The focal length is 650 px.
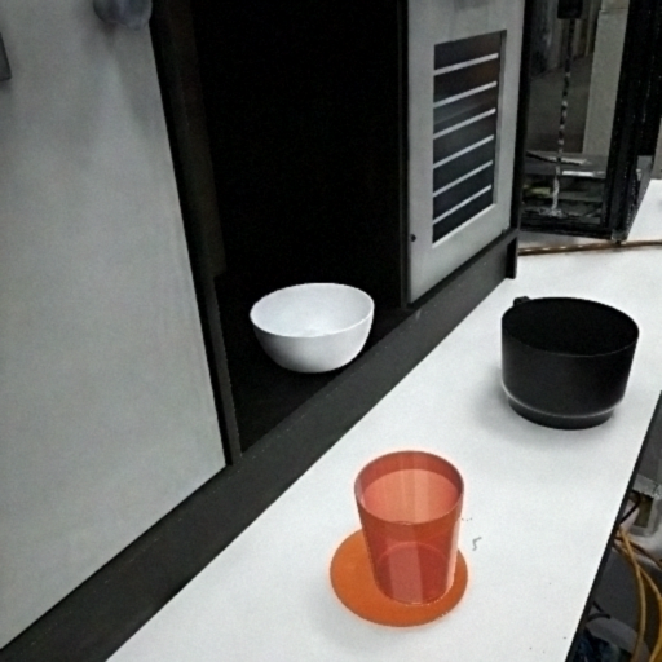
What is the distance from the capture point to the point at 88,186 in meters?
0.338

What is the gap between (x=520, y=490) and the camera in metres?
0.558

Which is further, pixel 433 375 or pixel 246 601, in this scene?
pixel 433 375

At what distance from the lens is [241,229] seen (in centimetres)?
79.4

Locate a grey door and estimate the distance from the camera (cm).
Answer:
(477, 133), 77.4 cm

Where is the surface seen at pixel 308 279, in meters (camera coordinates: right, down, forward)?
(-0.027, -0.060, 0.767)

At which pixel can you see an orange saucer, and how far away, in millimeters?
[357, 569], 490 millimeters

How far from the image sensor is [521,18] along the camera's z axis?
2.587 feet

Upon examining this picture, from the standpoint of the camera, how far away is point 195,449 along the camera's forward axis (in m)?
0.452

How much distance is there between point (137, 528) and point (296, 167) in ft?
1.408

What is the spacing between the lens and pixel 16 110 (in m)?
0.298

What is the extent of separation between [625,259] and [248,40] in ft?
2.135

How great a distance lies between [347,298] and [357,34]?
0.249 metres

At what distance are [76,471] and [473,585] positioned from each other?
0.951 feet

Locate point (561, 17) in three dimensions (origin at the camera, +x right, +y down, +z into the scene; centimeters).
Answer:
(32.8, -44.6, 92.1)

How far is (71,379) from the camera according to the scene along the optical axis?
0.355m

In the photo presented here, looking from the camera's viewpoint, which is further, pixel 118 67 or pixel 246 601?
pixel 246 601

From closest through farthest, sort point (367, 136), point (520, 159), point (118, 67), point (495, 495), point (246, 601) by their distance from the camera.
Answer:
1. point (118, 67)
2. point (246, 601)
3. point (495, 495)
4. point (367, 136)
5. point (520, 159)

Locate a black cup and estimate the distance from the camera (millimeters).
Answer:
[570,382], 592 millimeters

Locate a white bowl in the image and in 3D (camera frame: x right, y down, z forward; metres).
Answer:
(320, 341), at (-0.009, 0.009, 0.560)

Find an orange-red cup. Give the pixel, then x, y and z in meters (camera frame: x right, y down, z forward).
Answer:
(388,502), at (0.043, 0.129, 0.487)

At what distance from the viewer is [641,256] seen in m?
0.996
